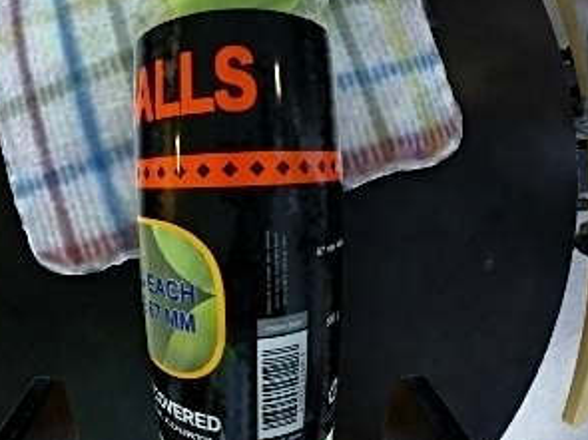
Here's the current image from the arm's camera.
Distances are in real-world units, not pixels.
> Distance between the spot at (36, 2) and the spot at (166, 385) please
20.2 cm
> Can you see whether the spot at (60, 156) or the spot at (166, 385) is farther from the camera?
The spot at (60, 156)
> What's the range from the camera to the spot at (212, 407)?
10.6 cm
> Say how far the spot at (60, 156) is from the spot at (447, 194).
20.5 cm
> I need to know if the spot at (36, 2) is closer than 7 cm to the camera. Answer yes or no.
No
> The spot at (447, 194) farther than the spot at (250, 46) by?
10.3 cm
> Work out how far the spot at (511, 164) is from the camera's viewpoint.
20.3 cm
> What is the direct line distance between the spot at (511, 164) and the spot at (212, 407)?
20.8 cm
